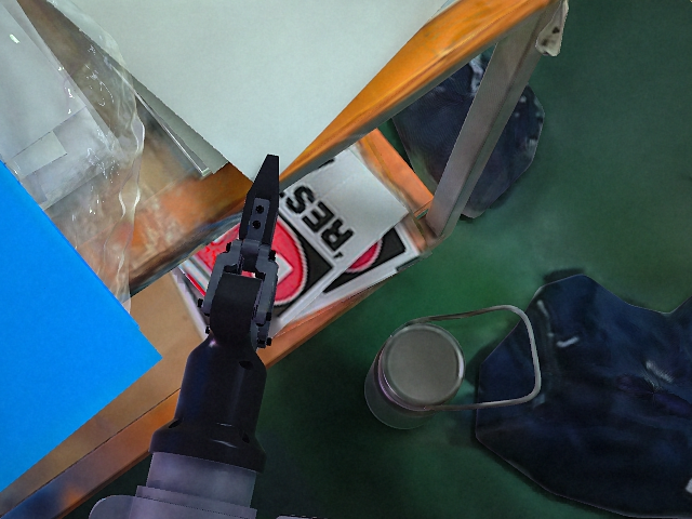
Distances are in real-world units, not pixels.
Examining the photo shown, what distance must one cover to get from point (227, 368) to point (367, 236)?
719mm

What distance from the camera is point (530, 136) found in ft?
4.945

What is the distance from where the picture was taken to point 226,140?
67.8 centimetres

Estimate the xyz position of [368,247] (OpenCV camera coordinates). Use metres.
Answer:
(0.027, -0.015, 1.321)

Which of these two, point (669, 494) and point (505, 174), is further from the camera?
point (505, 174)

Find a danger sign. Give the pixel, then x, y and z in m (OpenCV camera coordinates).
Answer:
(382, 264), at (0.045, 0.006, 1.321)

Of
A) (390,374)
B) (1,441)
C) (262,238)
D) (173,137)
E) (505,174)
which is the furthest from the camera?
(505,174)

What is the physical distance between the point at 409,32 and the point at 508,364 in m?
0.791

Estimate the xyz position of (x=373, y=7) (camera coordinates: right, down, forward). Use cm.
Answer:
(1.8, -16.8, 71.0)

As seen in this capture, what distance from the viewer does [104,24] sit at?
69.3 cm

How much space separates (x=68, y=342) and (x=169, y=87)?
184 mm

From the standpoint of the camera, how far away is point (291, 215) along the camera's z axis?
132.5 centimetres

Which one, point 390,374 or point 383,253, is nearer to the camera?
point 390,374

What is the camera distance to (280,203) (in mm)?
1328

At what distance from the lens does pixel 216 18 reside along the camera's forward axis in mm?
700

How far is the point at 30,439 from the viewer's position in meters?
0.585

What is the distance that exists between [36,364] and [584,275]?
1.015m

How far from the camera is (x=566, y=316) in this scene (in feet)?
4.688
